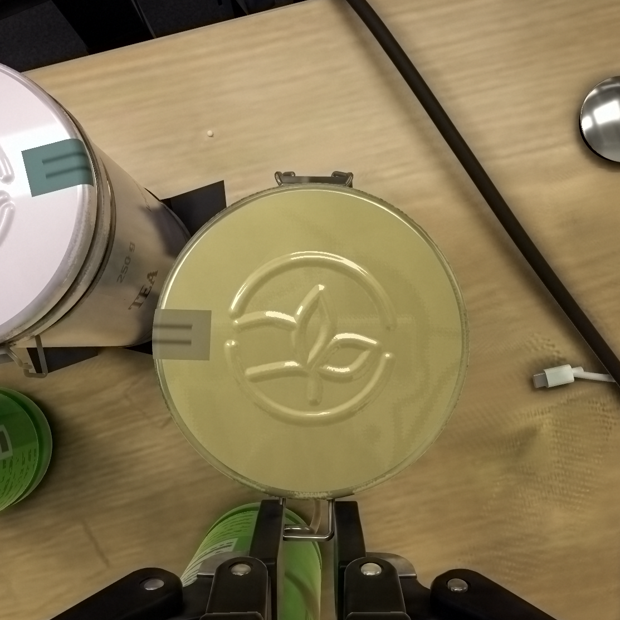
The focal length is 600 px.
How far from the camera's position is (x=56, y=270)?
174 millimetres

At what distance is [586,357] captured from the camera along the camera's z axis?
0.336 m

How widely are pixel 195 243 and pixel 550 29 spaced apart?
0.287 meters

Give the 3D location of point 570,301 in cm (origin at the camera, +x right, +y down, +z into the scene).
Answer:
(14.2, -0.5, 32.2)

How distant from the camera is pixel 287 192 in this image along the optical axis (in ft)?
0.566

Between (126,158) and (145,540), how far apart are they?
0.714ft

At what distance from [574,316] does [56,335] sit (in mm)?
258

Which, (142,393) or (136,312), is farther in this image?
(142,393)

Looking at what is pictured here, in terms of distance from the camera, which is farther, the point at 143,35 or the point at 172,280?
the point at 143,35

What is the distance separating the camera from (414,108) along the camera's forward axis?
346 mm

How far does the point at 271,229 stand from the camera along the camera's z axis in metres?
0.172

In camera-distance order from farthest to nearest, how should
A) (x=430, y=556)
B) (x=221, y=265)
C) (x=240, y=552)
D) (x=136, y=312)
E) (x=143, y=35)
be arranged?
(x=143, y=35) > (x=430, y=556) > (x=136, y=312) > (x=221, y=265) > (x=240, y=552)

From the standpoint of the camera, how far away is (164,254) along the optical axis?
27.2 centimetres

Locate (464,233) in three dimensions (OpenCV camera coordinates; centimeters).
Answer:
(8.9, -4.4, 34.2)

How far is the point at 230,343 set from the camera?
0.558 ft

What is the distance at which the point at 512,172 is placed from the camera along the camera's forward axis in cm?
34.3

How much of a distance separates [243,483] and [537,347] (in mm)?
225
